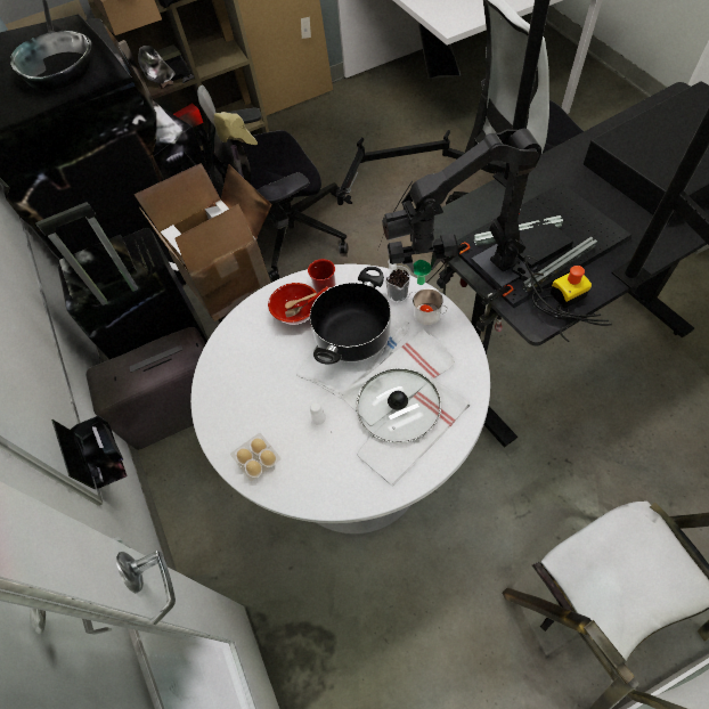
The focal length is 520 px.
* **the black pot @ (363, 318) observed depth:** 1.6 meters
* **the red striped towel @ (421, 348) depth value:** 1.6 meters
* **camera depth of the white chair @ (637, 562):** 1.6 meters
